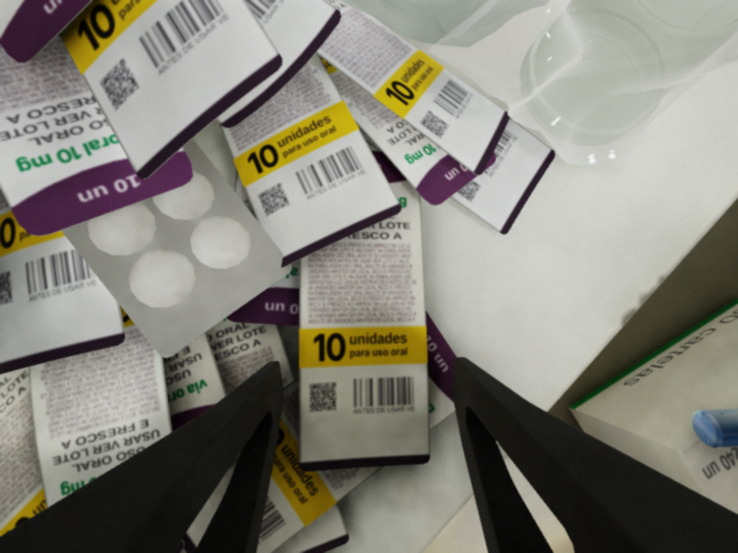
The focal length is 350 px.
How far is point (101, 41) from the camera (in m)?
0.080
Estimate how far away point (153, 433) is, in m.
0.103
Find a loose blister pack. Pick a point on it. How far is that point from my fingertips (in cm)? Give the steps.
Where the fingertips would meet: pixel (367, 374), depth ≈ 11.3 cm
Loose blister pack: pixel (202, 278), depth ≈ 9.5 cm
Forward = object depth - fingertip depth = 9.5 - 11.3 = -1.8 cm
Right of the fingertips ≈ -4.5 cm
Down from the fingertips ≈ -3.1 cm
Total distance = √(forward² + right² + down²) = √((-1.8)² + (-4.5)² + (-3.1)²) = 5.8 cm
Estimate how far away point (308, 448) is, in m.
0.108
